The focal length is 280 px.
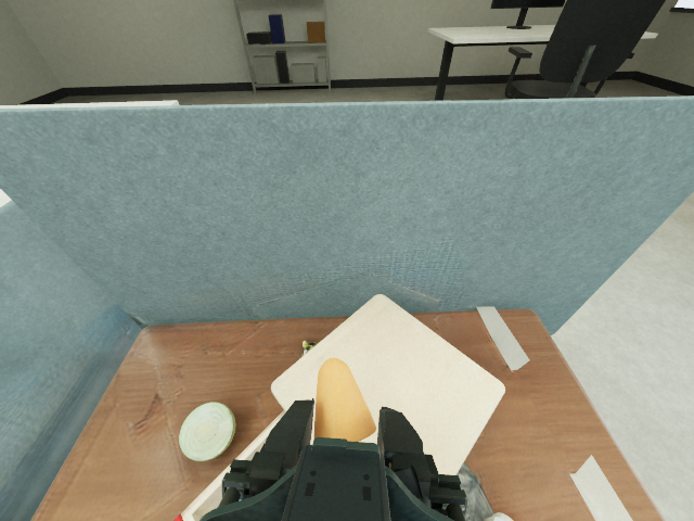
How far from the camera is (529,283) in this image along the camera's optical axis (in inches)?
15.36

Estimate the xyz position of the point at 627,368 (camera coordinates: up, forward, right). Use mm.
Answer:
(-395, 1011, 1027)

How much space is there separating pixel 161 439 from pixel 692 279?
6.875 feet

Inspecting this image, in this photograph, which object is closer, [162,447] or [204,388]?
[162,447]

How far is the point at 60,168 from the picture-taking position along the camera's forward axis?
0.816ft

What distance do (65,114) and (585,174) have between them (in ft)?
1.514

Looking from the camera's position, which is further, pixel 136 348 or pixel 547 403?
pixel 136 348

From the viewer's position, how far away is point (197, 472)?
0.918 ft

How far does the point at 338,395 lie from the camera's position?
155 mm

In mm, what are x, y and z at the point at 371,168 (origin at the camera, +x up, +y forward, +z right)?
(86, 260, 23)

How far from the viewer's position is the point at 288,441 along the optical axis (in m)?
0.122

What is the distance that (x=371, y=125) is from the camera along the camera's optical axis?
0.763ft

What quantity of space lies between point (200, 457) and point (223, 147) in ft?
0.956

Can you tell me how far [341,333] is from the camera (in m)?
0.275

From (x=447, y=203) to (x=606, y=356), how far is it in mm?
1232

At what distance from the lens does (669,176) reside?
0.277 meters

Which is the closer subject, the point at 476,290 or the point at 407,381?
the point at 407,381
